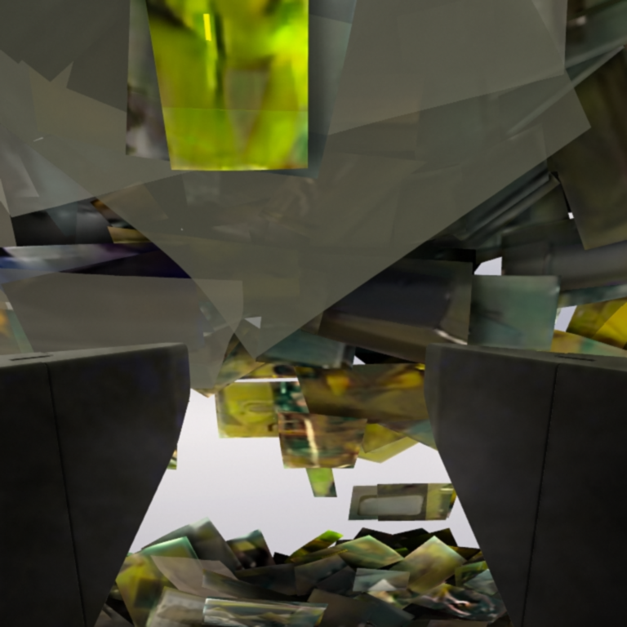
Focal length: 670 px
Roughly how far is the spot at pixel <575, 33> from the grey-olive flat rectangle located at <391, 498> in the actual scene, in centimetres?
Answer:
19.4 cm
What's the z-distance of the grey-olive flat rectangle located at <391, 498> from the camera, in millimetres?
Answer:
276 mm
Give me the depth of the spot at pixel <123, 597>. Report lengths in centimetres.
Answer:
28.0 cm
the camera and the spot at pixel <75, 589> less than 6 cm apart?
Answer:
no
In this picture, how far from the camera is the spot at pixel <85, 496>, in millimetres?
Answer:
81 mm
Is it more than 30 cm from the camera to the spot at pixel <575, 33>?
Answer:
no
